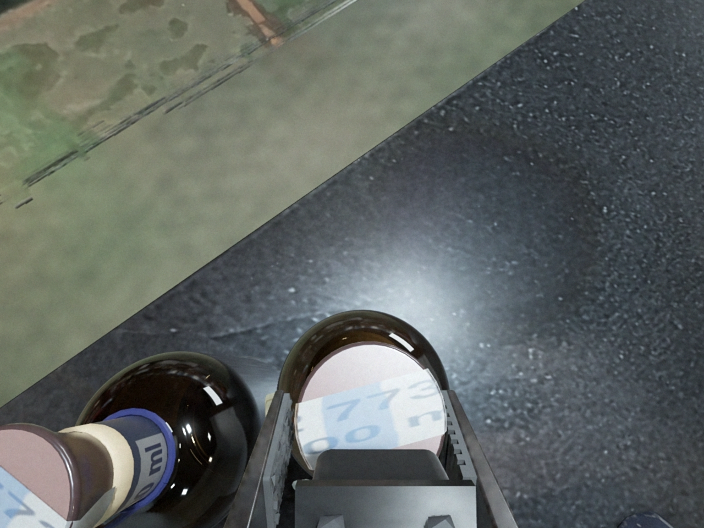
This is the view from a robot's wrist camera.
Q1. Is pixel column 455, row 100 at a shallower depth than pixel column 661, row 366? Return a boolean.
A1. false

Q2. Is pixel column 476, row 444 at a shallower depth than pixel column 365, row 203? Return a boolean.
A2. true

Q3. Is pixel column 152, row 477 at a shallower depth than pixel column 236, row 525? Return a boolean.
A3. false

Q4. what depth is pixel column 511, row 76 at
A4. approximately 427 mm

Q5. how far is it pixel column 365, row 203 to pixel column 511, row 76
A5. approximately 226 mm

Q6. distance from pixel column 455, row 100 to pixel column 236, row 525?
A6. approximately 430 mm

